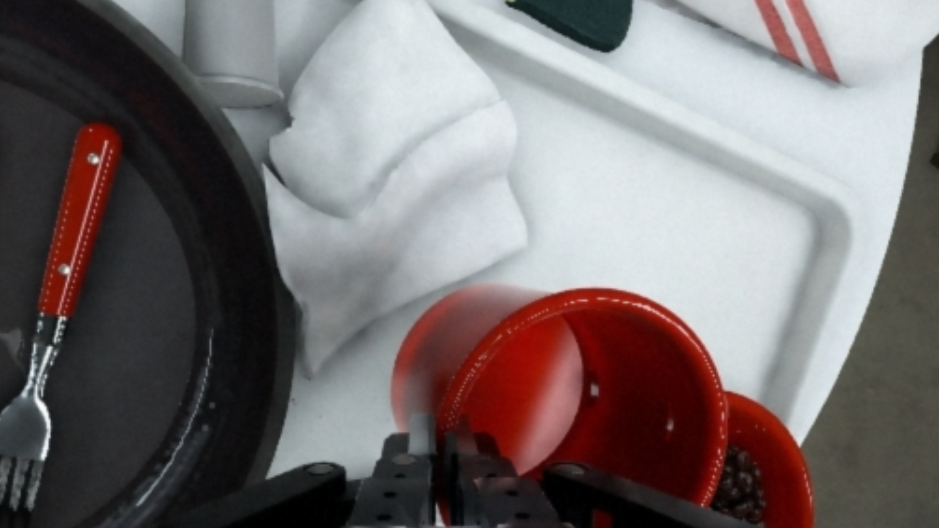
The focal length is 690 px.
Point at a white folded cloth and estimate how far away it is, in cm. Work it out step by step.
Location: (401, 143)
Edge pixels: (302, 73), (437, 289)
Apparent span = √((437 − 302)² + (289 − 73)²) = 255 px
Actual span ≈ 12.5 cm
Distance from the camera = focal length × actual span / apparent span = 690 × 12.5 / 255 = 33.8 cm
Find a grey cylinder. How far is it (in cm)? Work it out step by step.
Location: (219, 34)
Edge pixels: (183, 20), (274, 13)
Apparent span = √((274 − 183)² + (20 − 13)²) = 91 px
Actual span ≈ 3.9 cm
Distance from the camera = focal length × actual span / apparent span = 690 × 3.9 / 91 = 29.6 cm
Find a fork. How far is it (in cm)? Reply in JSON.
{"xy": [75, 240], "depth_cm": 30.1}
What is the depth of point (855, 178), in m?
0.439
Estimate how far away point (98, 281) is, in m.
0.317
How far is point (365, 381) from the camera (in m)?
0.361
